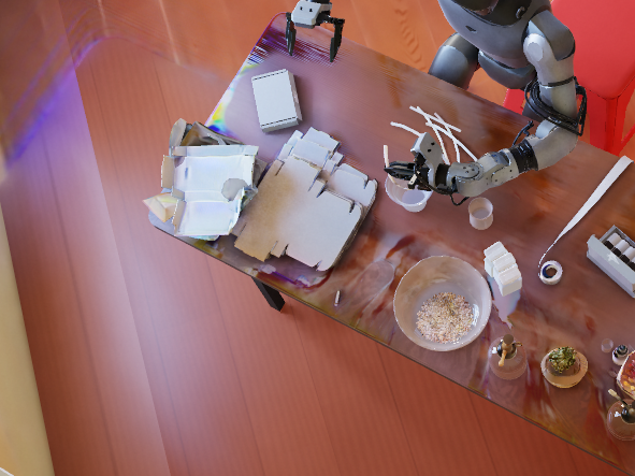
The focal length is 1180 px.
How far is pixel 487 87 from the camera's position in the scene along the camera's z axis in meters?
3.374

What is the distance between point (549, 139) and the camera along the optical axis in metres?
2.259

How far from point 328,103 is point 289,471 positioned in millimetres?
1008

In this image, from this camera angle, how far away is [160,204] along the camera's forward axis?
2532mm

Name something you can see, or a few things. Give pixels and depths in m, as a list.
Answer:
- white sticker roll (611, 174): 2.449 m
- grey cardboard box (619, 272): 2.274 m
- flattened white boxes (343, 179): 2.538 m
- unfolded box (201, 169): 2.553 m
- translucent scalloped bowl (409, 296): 2.416 m

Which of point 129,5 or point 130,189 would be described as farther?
point 129,5

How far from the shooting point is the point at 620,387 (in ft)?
7.535

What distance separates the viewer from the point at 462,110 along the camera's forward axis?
8.410ft

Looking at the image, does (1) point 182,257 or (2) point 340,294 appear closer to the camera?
(2) point 340,294

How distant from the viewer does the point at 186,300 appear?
10.743 ft

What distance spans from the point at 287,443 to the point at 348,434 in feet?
0.533

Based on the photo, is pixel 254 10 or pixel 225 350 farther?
pixel 254 10

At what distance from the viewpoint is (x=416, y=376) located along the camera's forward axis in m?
3.101

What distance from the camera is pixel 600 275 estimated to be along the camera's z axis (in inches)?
93.98

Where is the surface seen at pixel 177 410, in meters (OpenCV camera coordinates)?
(-0.374, 0.463, 3.163)

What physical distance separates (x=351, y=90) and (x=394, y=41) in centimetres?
89.9

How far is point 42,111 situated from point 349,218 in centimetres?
144.6

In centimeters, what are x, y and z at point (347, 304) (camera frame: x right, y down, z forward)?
(6.2, 13.8, 245.1)
